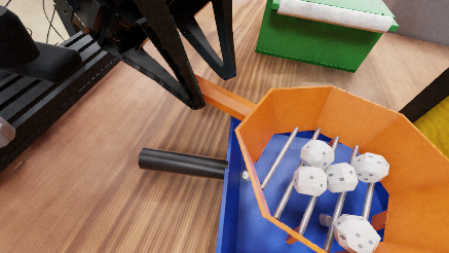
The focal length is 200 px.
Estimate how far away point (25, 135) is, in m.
0.169
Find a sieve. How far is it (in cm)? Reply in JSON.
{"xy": [412, 237], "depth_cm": 12.0}
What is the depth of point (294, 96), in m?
0.165
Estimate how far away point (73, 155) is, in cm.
17.1
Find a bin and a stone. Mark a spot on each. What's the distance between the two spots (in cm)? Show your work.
Bin: pixel (289, 29), depth ≈ 26.3 cm
Stone: pixel (368, 172), depth ≈ 14.3 cm
Offset across the image ≈ 17.8 cm
Depth offset = 26.3 − 14.3 = 12.0 cm
Distance = √(offset across the image² + depth offset²) = √(17.8² + 12.0²) = 21.5 cm
